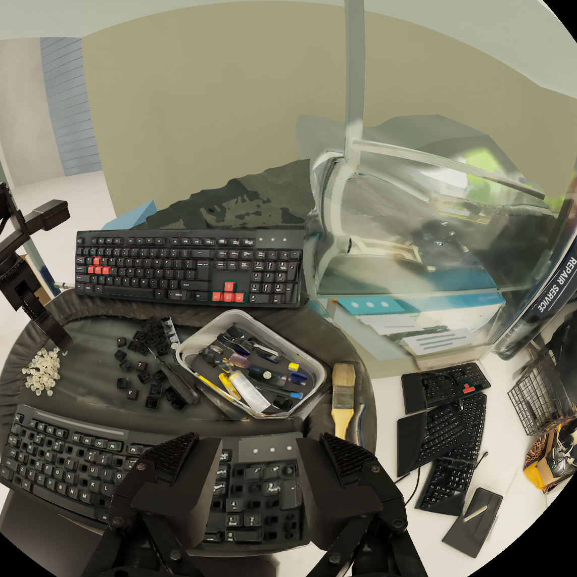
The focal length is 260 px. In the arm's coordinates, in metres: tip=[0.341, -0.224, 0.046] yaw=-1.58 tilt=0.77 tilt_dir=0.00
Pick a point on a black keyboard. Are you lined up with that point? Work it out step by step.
Black keyboard: pixel (259, 262)
Where the gripper would land if it went straight down: (260, 461)
Gap right in the picture ≈ -0.003 m
Gap up in the picture ≈ 0.284 m
Picture right, in the arm's axes = (cos(yaw), sin(yaw)) = (cos(-1.58), sin(-1.58)) = (-0.009, -1.000)
Picture up, in the arm's axes = (-sin(yaw), cos(yaw)) = (1.000, -0.009)
Move = gap right · picture right + gap up · picture up = -0.003 · (-0.009, -1.000) + 0.284 · (1.000, -0.009) = (0.284, 0.000) m
Target = tip + move = (0.341, -0.224) + (0.284, 0.000) = (0.625, -0.224) m
Distance to move = √(0.284² + 0.000²) = 0.284 m
Lined up (within 0.02 m)? 0.284 ≥ 0.02, so no
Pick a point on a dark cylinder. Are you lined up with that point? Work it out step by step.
Dark cylinder: pixel (281, 378)
Where the gripper would land if it went straight down: (260, 461)
Gap right in the picture ≈ 0.027 m
Gap up in the picture ≈ 0.112 m
Picture right, in the arm's axes = (cos(yaw), sin(yaw)) = (cos(-1.58), sin(-1.58)) = (-0.009, -1.000)
Picture up, in the arm's axes = (-sin(yaw), cos(yaw)) = (1.000, -0.009)
Move = gap right · picture right + gap up · picture up = 0.027 · (-0.009, -1.000) + 0.112 · (1.000, -0.009) = (0.112, -0.028) m
Target = tip + move = (0.341, -0.224) + (0.112, -0.028) = (0.453, -0.252) m
Distance to move = √(0.112² + (-0.028)²) = 0.115 m
Lined up (within 0.02 m)? 0.115 ≥ 0.02, so no
